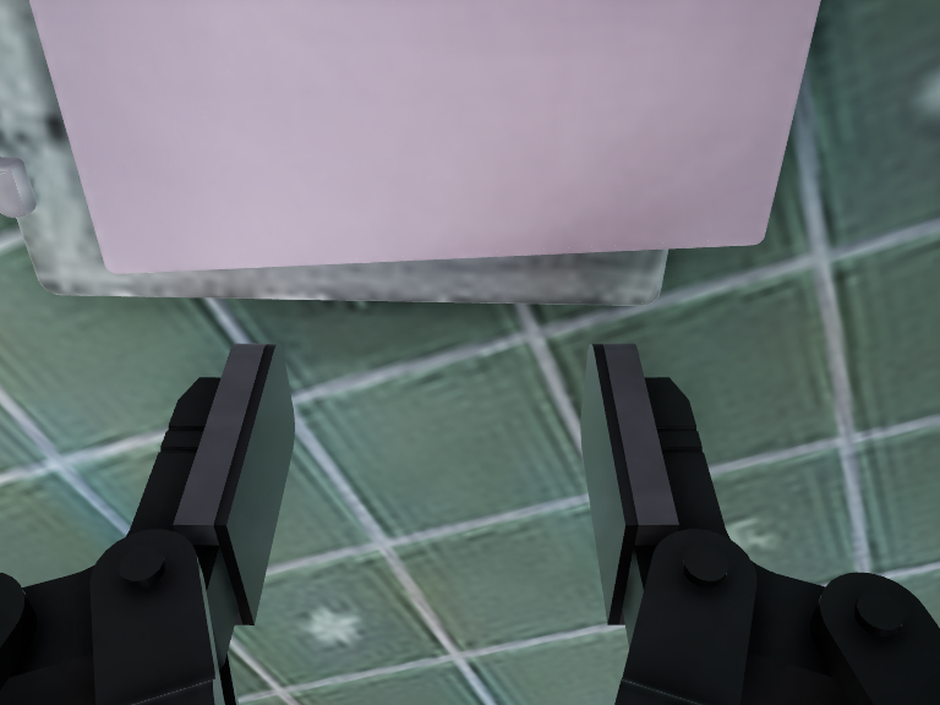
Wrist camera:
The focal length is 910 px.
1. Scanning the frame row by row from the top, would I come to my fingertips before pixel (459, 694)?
Yes.
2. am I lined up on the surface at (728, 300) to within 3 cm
No.
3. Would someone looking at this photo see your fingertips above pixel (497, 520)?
Yes.
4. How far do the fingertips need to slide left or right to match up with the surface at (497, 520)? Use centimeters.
1.1 cm to the right.
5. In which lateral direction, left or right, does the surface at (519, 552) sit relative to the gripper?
Right.
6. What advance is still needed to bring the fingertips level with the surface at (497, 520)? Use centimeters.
2.0 cm.
